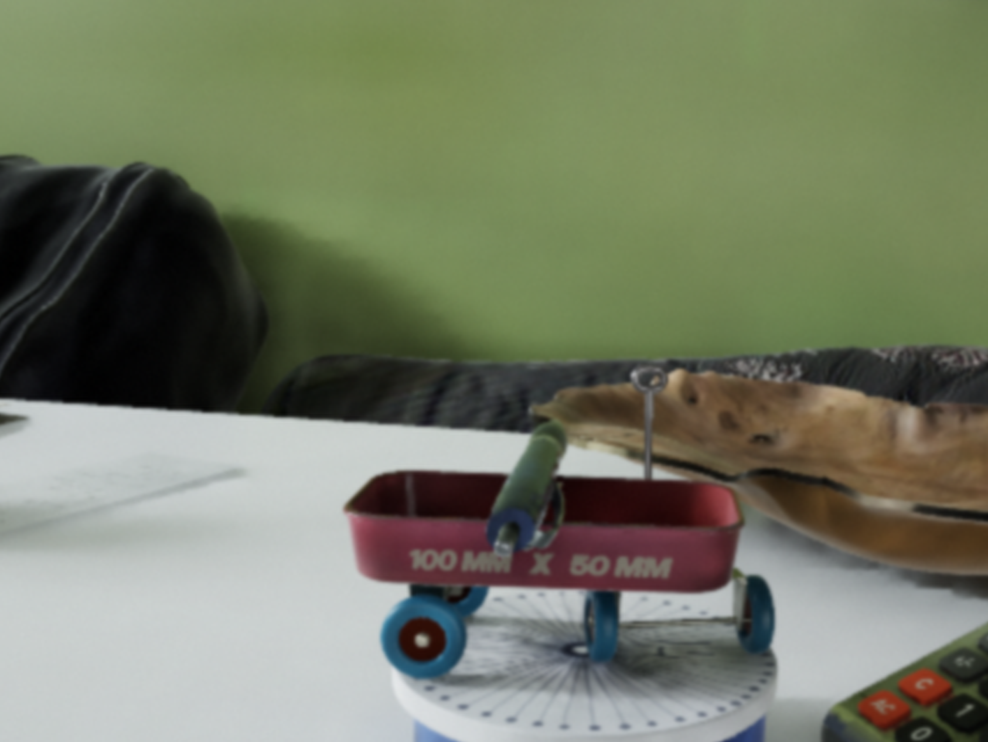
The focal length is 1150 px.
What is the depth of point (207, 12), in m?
1.342
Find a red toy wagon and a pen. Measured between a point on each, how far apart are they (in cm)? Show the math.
Red toy wagon: at (413, 522), depth ≈ 27.6 cm
Pen: at (543, 488), depth ≈ 27.5 cm
Difference in the image plane ≈ 3.2 cm
Depth difference = 27.6 - 27.5 = 0.1 cm
Total distance = sqrt(difference in the image plane^2 + depth difference^2) = sqrt(3.2^2 + 0.1^2) = 3.2 cm
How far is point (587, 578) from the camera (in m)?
0.282
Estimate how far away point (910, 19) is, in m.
1.237
